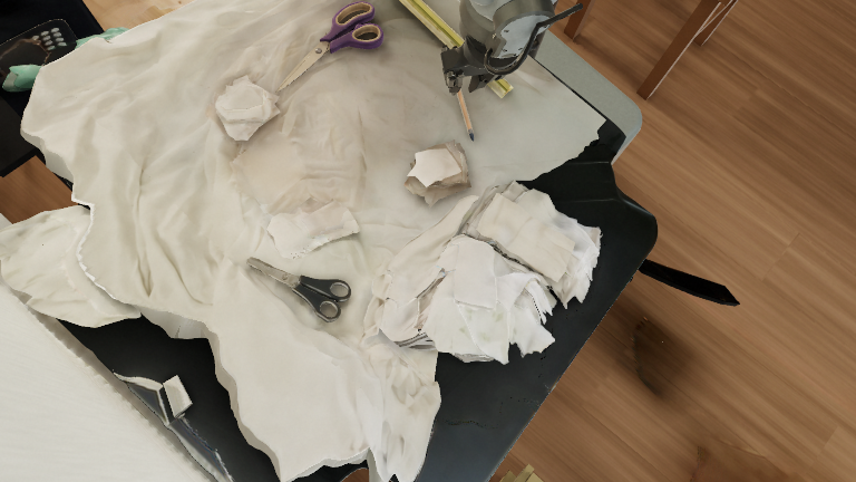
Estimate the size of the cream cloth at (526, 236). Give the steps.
Actual span ≈ 12.2 cm
Edge pixels: (486, 210), (567, 263)
Apparent span = √((567 - 486)² + (263 - 210)²) = 97 px
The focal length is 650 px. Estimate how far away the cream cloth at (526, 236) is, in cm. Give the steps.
Distance = focal length · actual span / apparent span = 650 · 12.2 / 97 = 81.8 cm
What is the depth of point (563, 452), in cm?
146.6
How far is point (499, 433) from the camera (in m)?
0.765
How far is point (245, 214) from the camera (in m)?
0.805
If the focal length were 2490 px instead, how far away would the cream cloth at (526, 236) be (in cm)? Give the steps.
Distance = focal length · actual span / apparent span = 2490 · 12.2 / 97 = 313.2 cm
